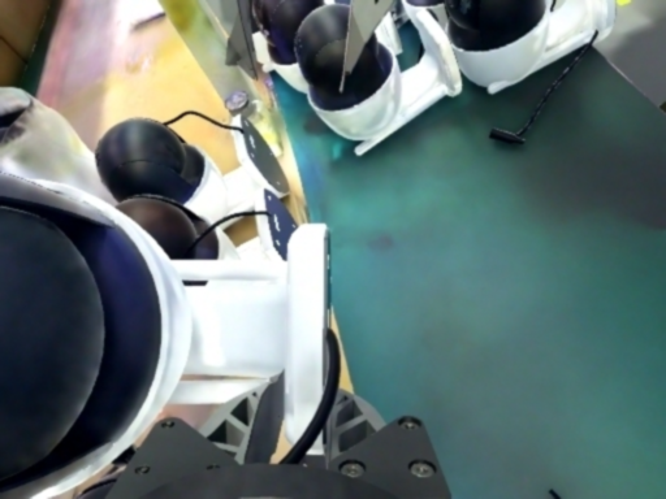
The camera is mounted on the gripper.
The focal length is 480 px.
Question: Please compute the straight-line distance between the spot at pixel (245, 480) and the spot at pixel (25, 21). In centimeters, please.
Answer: Approx. 134.9 centimeters.

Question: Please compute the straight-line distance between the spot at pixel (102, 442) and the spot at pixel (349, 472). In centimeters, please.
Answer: Approx. 8.9 centimeters.

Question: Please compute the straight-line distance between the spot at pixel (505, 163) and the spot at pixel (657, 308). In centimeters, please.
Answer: Approx. 20.3 centimeters.

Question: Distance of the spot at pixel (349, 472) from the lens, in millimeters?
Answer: Approx. 105 millimeters.

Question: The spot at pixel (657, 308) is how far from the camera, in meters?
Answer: Approx. 0.390 meters.

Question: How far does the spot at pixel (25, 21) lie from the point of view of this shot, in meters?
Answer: Approx. 1.092 meters.

